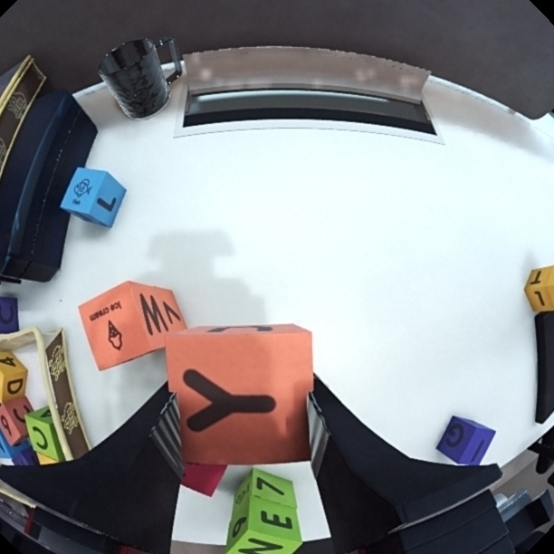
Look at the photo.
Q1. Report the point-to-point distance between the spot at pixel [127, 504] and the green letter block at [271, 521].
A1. About 7.5 in.

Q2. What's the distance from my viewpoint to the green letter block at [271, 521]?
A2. About 5.9 in.

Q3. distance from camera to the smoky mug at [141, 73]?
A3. About 7.9 in.

